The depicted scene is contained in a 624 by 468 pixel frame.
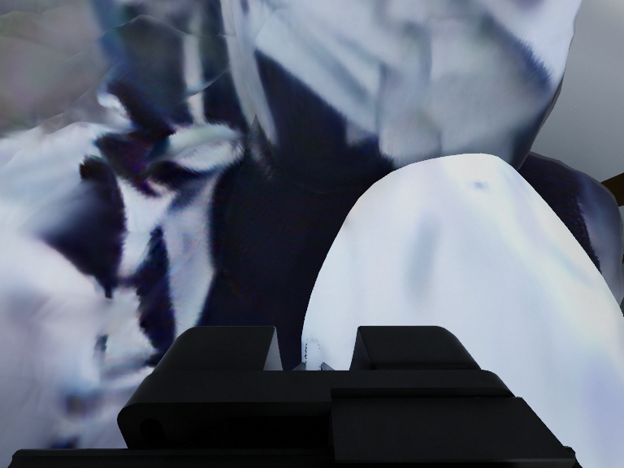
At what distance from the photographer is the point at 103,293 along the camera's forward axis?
0.211 metres

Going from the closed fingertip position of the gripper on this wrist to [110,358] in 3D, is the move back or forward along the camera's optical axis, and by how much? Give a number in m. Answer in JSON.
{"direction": "forward", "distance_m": 0.036}

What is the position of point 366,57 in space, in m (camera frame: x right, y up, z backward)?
(0.057, 0.184, -0.239)

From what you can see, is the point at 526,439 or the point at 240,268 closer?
the point at 526,439

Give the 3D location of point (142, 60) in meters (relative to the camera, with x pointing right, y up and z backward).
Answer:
(-0.209, 0.214, -0.282)

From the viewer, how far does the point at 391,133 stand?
24.4 cm

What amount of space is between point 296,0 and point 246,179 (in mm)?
207

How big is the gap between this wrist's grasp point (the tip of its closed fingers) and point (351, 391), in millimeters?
125

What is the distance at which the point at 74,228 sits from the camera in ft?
0.693

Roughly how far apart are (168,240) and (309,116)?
18.6 centimetres

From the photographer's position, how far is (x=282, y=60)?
24.6cm

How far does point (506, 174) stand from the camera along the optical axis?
0.219m

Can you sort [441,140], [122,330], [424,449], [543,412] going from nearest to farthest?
[424,449] → [543,412] → [122,330] → [441,140]

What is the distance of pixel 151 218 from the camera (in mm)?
226

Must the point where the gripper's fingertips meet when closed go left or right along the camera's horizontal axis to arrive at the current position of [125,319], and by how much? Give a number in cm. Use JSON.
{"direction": "left", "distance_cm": 15.8}

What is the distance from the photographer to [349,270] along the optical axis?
166 millimetres

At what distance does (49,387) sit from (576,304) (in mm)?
423

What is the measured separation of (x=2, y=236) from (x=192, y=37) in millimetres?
286

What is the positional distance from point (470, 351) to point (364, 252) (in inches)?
3.85

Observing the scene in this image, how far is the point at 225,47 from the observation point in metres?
0.291

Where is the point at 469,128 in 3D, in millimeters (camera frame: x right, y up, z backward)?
(160, 107, -233)

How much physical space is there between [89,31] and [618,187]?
79.1 centimetres

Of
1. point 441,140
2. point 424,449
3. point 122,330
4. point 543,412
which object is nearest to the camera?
point 424,449

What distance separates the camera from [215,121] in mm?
263

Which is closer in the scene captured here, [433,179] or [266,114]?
[433,179]

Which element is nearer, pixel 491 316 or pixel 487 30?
pixel 491 316

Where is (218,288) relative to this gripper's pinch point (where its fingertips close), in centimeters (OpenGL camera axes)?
(-9.3, 3.0, -8.3)
